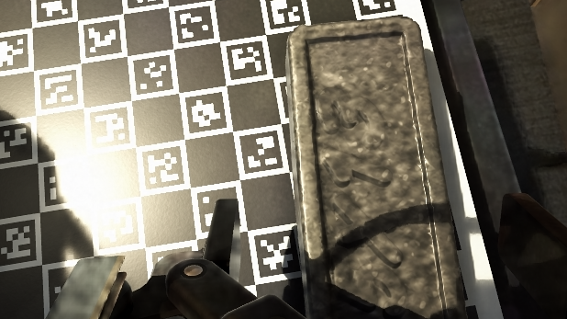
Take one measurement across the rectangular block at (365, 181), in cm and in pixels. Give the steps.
Real size ≈ 5.2 cm
Edge pixels: (293, 189), (444, 174)
Apparent size = sqrt((444 - 293)^2 + (189 - 174)^2) = 152 px
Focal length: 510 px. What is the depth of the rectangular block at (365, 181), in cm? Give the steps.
Distance = focal length * real size / apparent size = 510 * 5.2 / 152 = 17.4 cm
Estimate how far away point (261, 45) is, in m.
0.22
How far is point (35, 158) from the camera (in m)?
0.21
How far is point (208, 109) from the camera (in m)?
0.21
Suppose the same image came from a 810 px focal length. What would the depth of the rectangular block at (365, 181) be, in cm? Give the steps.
Distance = focal length * real size / apparent size = 810 * 5.2 / 152 = 27.7 cm
